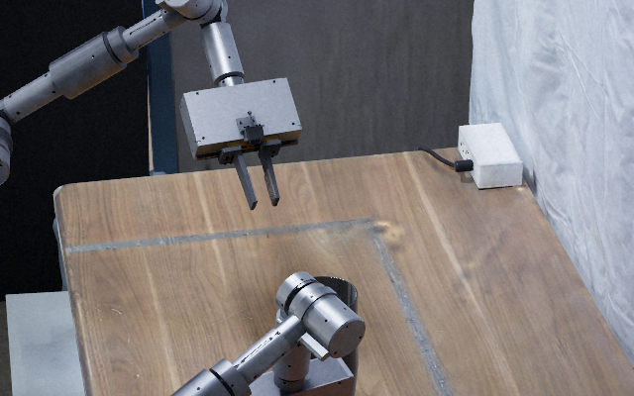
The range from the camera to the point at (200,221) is 3.5m.
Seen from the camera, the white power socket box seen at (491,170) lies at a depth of 3.6m.
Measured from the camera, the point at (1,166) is 3.2m away.
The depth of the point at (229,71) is 3.1m.
